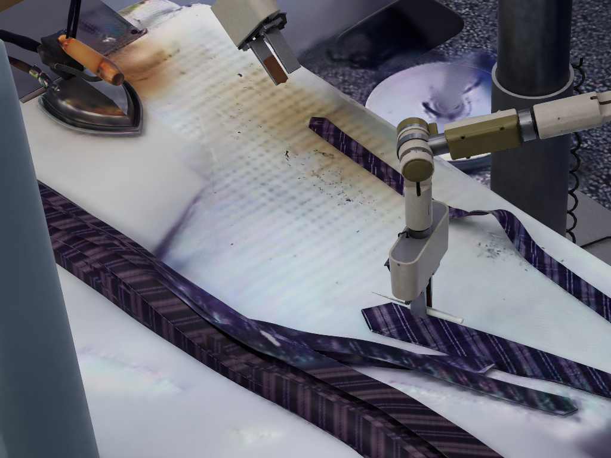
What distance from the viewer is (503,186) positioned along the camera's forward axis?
11.139ft

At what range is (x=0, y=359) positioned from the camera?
91.08 inches

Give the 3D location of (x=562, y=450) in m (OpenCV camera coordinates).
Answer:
(0.392, 0.338, 2.615)

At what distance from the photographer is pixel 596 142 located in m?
4.57

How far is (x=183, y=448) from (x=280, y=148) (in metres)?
0.73

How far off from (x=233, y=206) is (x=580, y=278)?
2.091 ft

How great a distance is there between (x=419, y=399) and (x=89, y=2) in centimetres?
131.3

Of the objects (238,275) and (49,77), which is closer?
(238,275)

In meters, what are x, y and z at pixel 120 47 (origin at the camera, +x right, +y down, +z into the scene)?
(-0.372, -0.366, 3.453)

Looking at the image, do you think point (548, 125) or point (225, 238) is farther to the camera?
point (225, 238)

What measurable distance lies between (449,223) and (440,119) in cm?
165.5

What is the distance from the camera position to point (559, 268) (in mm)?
2902

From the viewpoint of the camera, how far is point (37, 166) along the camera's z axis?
125.97 inches

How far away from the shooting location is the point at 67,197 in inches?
123.12

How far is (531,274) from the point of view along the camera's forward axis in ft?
9.52

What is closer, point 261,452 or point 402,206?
point 261,452

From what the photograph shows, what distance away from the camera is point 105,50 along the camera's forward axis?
136.19 inches

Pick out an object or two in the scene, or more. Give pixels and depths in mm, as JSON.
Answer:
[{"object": "purple striped necktie", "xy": [561, 368], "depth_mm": 2733}, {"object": "dark clothes iron", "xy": [87, 110], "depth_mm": 3251}]
